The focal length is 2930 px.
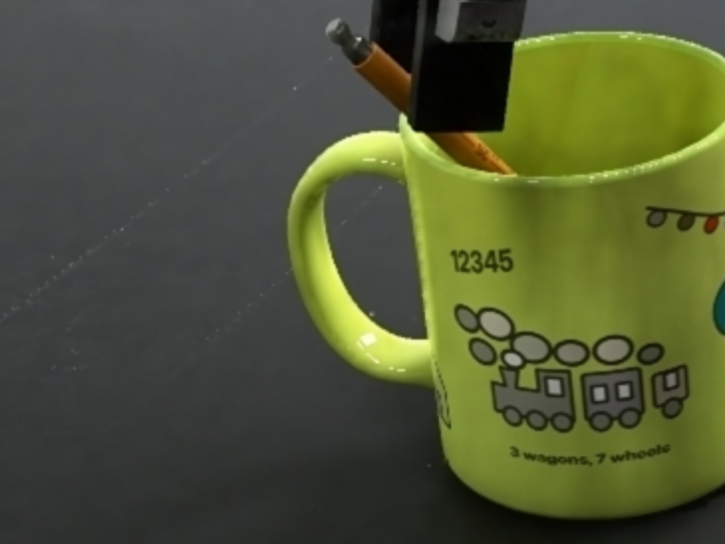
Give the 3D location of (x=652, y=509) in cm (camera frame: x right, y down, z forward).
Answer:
(7.1, 5.8, 72.5)

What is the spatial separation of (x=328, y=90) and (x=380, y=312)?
0.516 ft

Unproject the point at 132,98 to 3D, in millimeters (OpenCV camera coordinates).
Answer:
(-78, -59, 988)

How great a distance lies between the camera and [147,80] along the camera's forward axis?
1000 mm

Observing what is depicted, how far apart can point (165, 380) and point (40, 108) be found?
20.1 cm

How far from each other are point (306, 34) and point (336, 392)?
24.7 cm

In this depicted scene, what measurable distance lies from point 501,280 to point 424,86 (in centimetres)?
6.4

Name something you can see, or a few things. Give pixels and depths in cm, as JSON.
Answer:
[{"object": "lime-green mug", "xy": [612, 241], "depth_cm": 68.9}]

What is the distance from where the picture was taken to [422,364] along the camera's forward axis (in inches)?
30.07

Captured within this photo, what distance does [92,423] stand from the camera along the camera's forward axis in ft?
2.623

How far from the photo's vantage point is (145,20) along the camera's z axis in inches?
41.20

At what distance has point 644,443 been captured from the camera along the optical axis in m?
0.716

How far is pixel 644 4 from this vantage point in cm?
100.6

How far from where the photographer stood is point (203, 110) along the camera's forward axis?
3.191ft

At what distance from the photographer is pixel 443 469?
0.758 m
